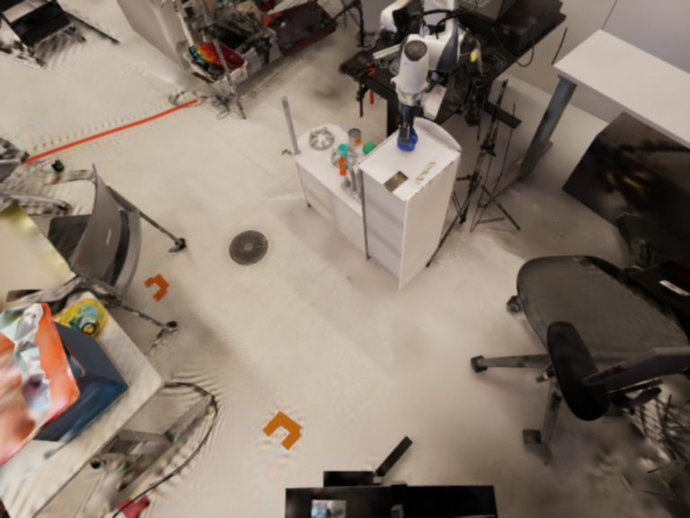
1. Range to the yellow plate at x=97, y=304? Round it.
1.7m
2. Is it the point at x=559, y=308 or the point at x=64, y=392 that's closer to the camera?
the point at x=64, y=392
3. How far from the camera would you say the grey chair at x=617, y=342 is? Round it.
1.5m
